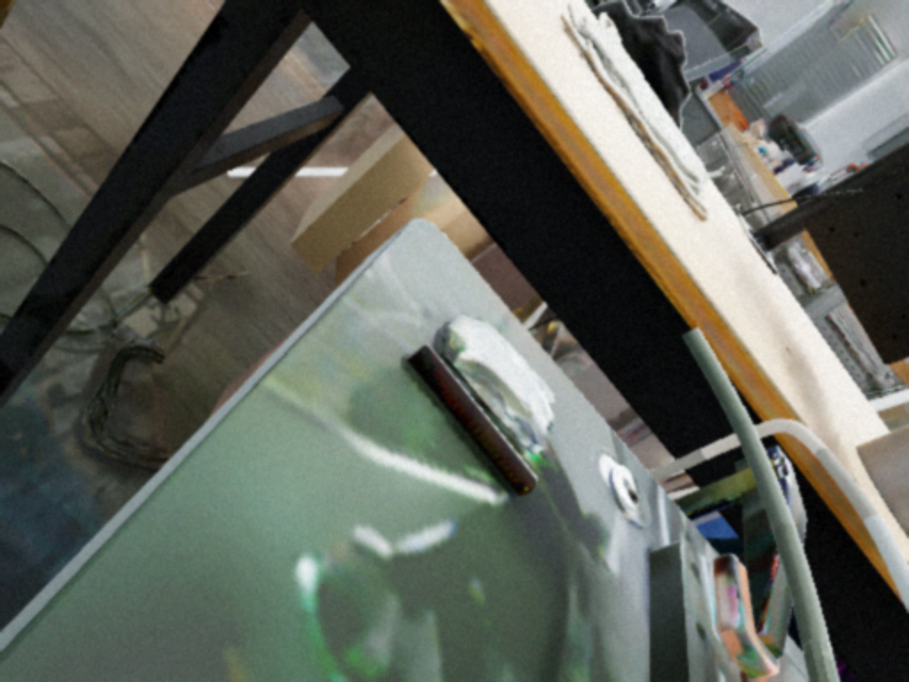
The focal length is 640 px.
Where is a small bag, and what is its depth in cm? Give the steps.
Position in the image: (480, 368)
Edges: (444, 328), (550, 434)
Span in the image = sqrt((550 - 444)^2 + (434 - 328)^2) = 150 px
True span ≈ 4.8 cm
Depth = focal length * true span / span in the image = 640 * 4.8 / 150 = 20.5 cm
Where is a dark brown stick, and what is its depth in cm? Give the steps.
Position in the image: (421, 356)
Edges: (415, 350), (531, 491)
Span in the image = sqrt((531 - 415)^2 + (491 - 350)^2) = 183 px
True span ≈ 5.3 cm
Depth = focal length * true span / span in the image = 640 * 5.3 / 183 = 18.5 cm
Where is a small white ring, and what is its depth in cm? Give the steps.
Position in the image: (634, 514)
Edges: (614, 465), (645, 527)
Span in the image = sqrt((645 - 614)^2 + (527 - 465)^2) = 69 px
True span ≈ 2.5 cm
Depth = focal length * true span / span in the image = 640 * 2.5 / 69 = 23.2 cm
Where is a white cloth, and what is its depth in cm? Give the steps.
Position in the image: (631, 102)
Edges: (583, 17), (709, 213)
Span in the image = sqrt((709 - 583)^2 + (213 - 17)^2) = 233 px
True span ≈ 19.0 cm
Depth = focal length * true span / span in the image = 640 * 19.0 / 233 = 52.2 cm
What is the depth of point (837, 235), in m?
0.521
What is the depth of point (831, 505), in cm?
41.9
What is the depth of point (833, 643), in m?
0.546
